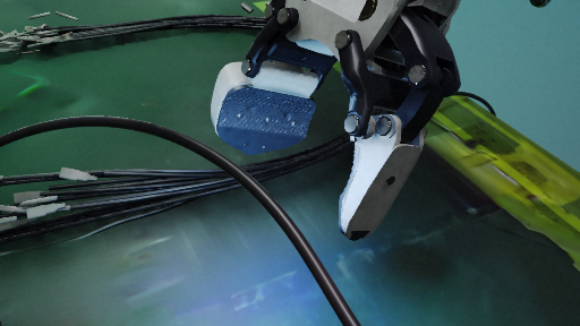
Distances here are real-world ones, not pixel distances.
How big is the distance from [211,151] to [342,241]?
242mm

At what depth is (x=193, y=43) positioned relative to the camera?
65.5cm

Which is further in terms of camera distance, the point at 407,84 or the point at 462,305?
the point at 462,305

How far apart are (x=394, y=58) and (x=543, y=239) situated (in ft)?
0.79

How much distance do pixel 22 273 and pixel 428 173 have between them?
318 mm

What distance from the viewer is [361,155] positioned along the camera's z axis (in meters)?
0.22

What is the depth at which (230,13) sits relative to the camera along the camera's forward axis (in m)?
0.73

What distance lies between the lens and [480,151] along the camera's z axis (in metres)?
0.49

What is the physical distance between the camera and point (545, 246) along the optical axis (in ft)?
1.30

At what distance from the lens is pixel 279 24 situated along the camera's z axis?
24.9 cm

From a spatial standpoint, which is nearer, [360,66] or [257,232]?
[360,66]

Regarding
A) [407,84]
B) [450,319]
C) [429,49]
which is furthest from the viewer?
[450,319]

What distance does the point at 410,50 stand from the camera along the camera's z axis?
0.674 feet

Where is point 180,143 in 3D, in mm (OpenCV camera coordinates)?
(-36, -6, 177)

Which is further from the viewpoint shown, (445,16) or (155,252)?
(155,252)

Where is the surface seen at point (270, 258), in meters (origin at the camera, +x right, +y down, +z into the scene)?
(-0.014, 0.067, 0.383)

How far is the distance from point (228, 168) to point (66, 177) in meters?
0.25

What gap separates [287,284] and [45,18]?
1.770 feet

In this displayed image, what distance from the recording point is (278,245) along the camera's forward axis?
39.3cm

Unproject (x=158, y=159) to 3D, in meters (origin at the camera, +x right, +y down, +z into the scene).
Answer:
(-0.114, -0.003, 0.472)

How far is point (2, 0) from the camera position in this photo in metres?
0.76

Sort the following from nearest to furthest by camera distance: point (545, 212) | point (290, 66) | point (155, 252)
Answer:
point (290, 66) → point (155, 252) → point (545, 212)

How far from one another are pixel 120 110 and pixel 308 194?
0.22 meters
